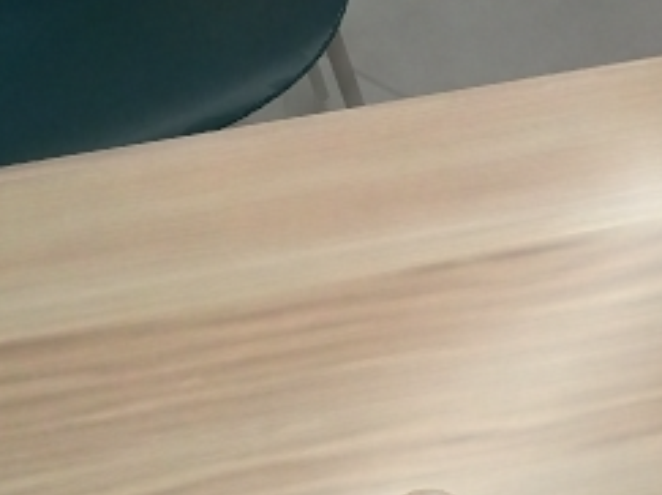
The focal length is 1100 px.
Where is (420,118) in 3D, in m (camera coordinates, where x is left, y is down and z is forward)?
(-0.035, -0.050, 0.427)

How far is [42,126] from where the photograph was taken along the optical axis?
815mm

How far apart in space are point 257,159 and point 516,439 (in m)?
0.147

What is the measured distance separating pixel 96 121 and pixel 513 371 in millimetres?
516

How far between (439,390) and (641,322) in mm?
75

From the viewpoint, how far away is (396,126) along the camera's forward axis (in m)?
0.427

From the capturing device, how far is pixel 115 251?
1.350ft

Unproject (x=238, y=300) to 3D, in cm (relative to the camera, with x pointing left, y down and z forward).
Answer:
(3.2, 1.9, 39.6)

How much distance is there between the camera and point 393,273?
0.395m

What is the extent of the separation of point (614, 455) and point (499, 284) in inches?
2.91

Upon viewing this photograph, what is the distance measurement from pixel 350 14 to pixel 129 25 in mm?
621

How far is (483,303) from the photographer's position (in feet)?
1.265

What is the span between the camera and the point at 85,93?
32.50 inches

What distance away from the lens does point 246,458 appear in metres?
0.367

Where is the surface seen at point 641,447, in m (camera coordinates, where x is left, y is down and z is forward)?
(-0.103, 0.067, 0.353)

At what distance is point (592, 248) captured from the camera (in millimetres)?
391

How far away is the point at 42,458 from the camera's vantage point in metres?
0.375
